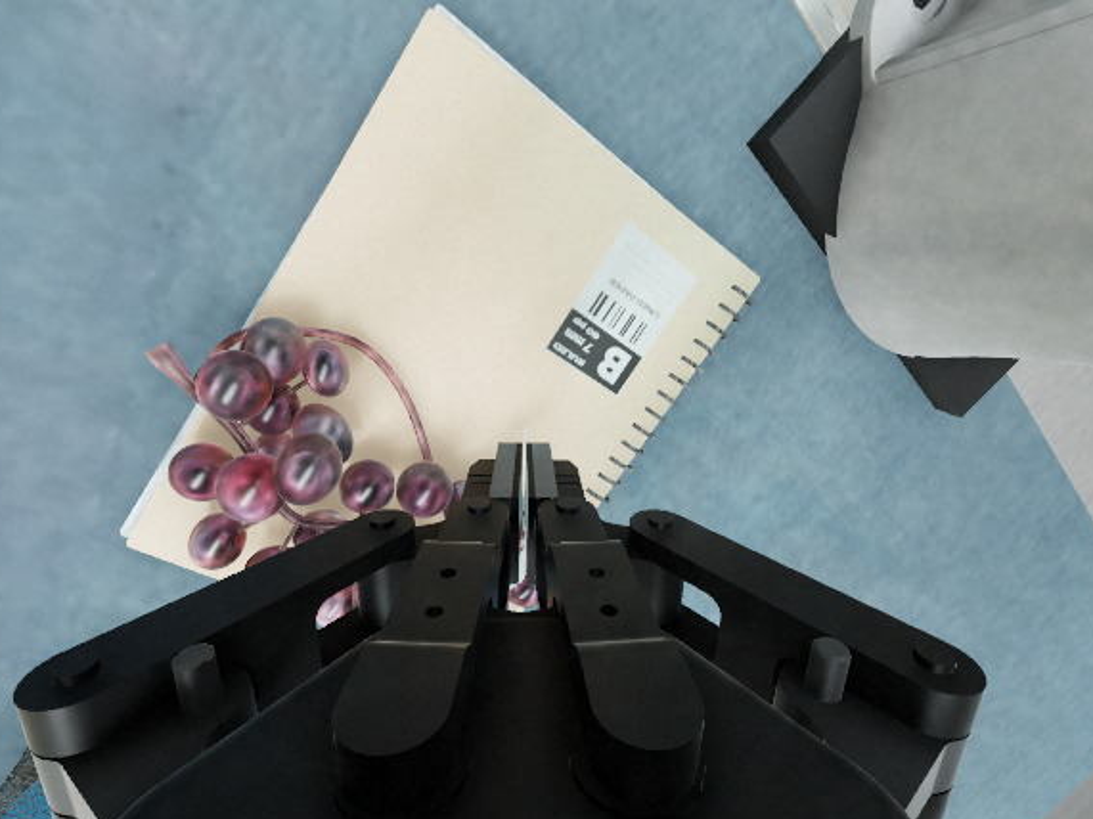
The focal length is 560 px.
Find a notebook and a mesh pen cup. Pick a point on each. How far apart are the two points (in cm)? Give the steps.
Notebook: at (584, 261), depth ≈ 20.6 cm
Mesh pen cup: at (16, 772), depth ≈ 20.1 cm
Difference in the image plane ≈ 27.4 cm
Depth difference = 20.6 - 20.1 = 0.5 cm
Distance = sqrt(difference in the image plane^2 + depth difference^2) = sqrt(27.4^2 + 0.5^2) = 27.4 cm
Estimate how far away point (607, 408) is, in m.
0.228
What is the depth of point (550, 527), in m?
0.109
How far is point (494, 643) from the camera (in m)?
0.079
